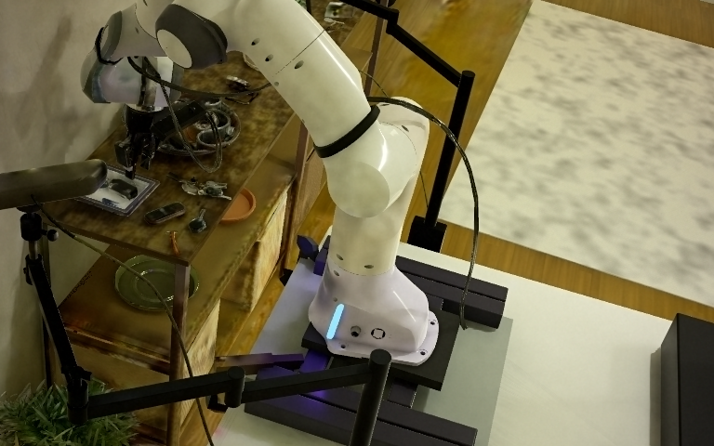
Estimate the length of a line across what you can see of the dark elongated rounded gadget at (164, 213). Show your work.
True size ≈ 9.1 cm
Edge pixels: (146, 221), (184, 206)
Size in the image = sqrt((184 - 146)^2 + (221 - 206)^2) = 41 px
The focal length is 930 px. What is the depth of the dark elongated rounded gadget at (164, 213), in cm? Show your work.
Distance from the camera = focal length * true size / size in the image = 930 * 9.1 / 41 = 206.4 cm
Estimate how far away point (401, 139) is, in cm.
134.4
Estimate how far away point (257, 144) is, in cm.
224.5
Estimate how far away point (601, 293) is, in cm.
321.7
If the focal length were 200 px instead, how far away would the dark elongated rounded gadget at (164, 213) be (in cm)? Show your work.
Distance from the camera = focal length * true size / size in the image = 200 * 9.1 / 41 = 44.4 cm
